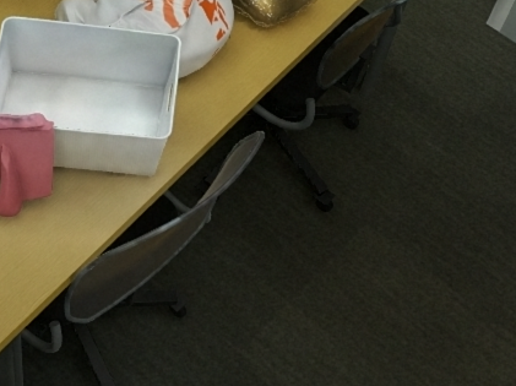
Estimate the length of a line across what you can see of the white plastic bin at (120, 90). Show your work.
Actual span ≈ 30.8 cm
Edge pixels: (71, 167), (87, 24)
Span in pixels = √((87 − 71)² + (167 − 24)²) = 144 px
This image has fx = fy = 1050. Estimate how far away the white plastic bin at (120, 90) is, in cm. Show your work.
Distance = focal length × actual span / span in pixels = 1050 × 30.8 / 144 = 224.6 cm
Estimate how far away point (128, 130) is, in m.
2.27
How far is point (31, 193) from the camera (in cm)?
210.2
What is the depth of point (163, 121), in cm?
218.3
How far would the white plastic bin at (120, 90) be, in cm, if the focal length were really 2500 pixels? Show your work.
Distance = focal length × actual span / span in pixels = 2500 × 30.8 / 144 = 534.7 cm
